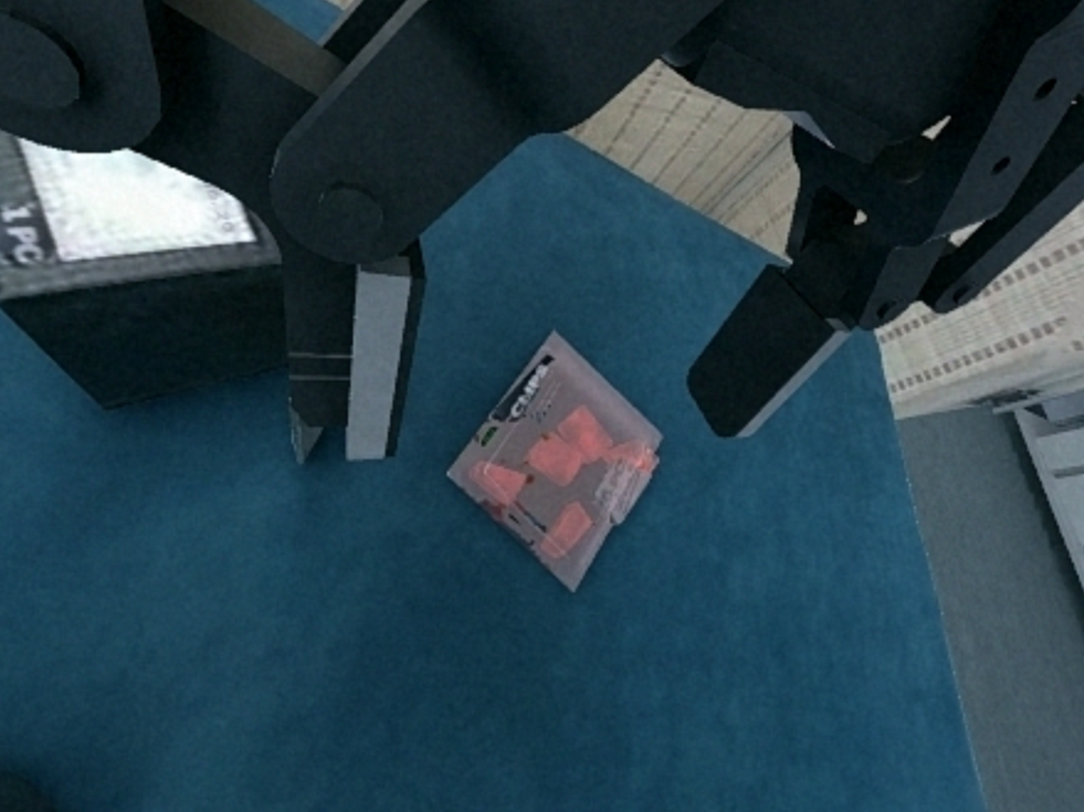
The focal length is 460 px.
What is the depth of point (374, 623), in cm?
22.5
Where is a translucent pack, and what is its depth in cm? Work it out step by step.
Pixel: (574, 480)
Edge pixels: (495, 409), (629, 510)
Size in pixels = sqrt((629 - 495)^2 + (510 - 409)^2) = 168 px
Real size: about 11.1 cm
Distance = focal length * real size / size in pixels = 460 * 11.1 / 168 = 30.4 cm
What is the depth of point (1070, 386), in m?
0.493
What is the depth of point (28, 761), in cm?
16.2
